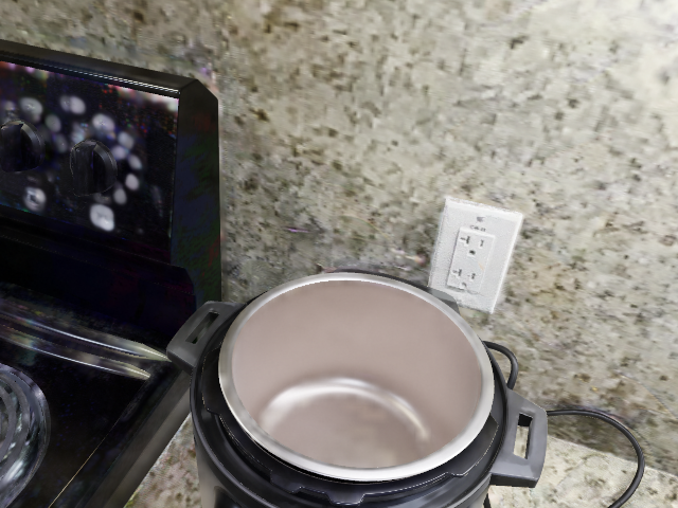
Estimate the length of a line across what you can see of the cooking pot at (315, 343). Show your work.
Real size: about 19.4 cm
Edges: (219, 378), (493, 378)
Size in the image = 493 - 219 = 274 px
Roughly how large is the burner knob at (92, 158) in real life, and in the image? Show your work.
Real size: about 4.4 cm
Edges: (90, 139), (96, 192)
Size in the image = sqrt((96 - 90)^2 + (192 - 139)^2) = 53 px
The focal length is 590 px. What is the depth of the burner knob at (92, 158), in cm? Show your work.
Distance = focal length * real size / size in the image = 590 * 4.4 / 53 = 49.0 cm
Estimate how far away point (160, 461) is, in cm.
58.4
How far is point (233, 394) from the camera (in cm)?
39.4
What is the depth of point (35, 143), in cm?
50.2
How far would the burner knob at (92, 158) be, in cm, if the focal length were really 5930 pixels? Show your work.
Distance = focal length * real size / size in the image = 5930 * 4.4 / 53 = 492.3 cm
